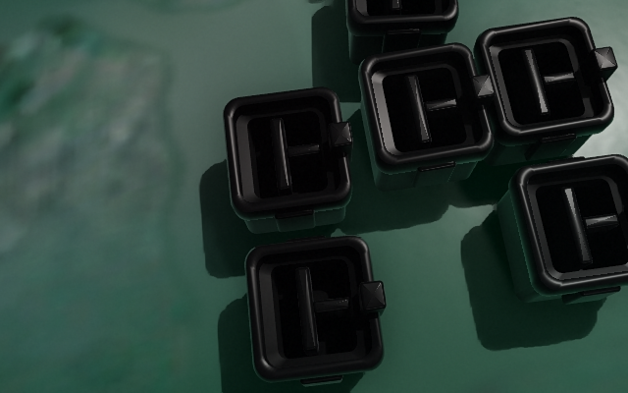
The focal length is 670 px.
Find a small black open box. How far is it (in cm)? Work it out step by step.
Location: (312, 320)
Edge pixels: (311, 236), (323, 384)
Size in the image = sqrt((323 - 311)^2 + (384 - 236)^2) = 148 px
True size ≈ 3.2 cm
Depth = focal length * true size / size in the image = 670 * 3.2 / 148 = 14.5 cm
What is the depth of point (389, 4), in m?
0.17
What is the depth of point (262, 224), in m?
0.17
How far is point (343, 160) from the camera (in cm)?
15.6
